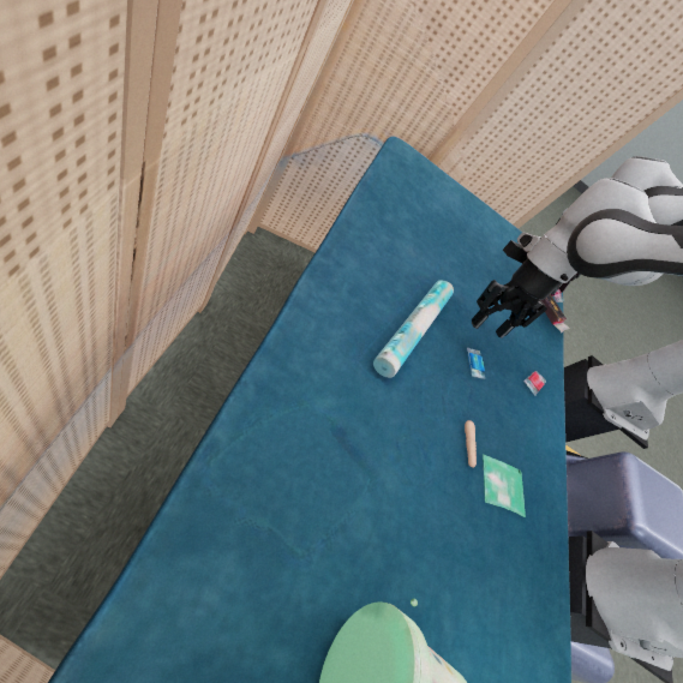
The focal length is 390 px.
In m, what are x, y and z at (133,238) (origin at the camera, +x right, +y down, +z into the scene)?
(-0.268, -0.134, 0.495)

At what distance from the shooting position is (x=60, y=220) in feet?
1.069

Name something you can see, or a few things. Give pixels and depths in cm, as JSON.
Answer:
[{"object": "green flat packet", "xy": [508, 486], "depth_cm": 76.9}, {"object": "light green bucket", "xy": [435, 681], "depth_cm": 43.6}]

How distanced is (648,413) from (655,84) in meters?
0.904

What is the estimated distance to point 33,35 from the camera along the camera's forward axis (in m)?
0.204

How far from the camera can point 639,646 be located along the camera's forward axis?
2.448 ft

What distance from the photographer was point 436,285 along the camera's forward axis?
0.892 meters

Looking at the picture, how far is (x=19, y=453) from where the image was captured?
0.548 meters

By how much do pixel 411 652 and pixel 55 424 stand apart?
1.991 feet

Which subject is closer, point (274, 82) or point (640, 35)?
point (274, 82)

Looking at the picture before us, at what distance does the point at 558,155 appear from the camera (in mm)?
1291

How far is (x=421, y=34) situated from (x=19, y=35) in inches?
44.28

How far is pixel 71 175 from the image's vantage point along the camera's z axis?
12.04 inches

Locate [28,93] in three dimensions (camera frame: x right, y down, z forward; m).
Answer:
(-0.186, -0.148, 0.222)

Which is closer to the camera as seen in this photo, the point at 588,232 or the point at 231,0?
the point at 231,0

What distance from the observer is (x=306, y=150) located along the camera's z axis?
53.21 inches

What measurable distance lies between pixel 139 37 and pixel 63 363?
0.408 metres
